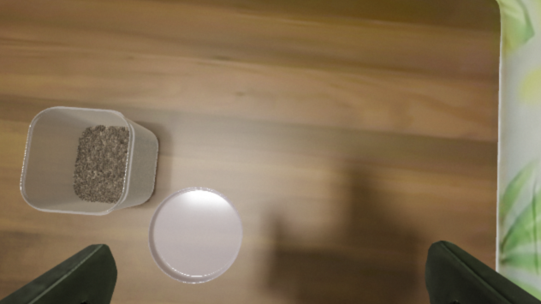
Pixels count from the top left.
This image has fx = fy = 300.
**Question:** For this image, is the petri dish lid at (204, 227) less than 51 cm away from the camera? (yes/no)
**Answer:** Yes

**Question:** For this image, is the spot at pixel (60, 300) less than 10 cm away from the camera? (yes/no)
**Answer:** Yes

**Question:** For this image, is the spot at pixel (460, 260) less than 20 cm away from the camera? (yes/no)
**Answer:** Yes

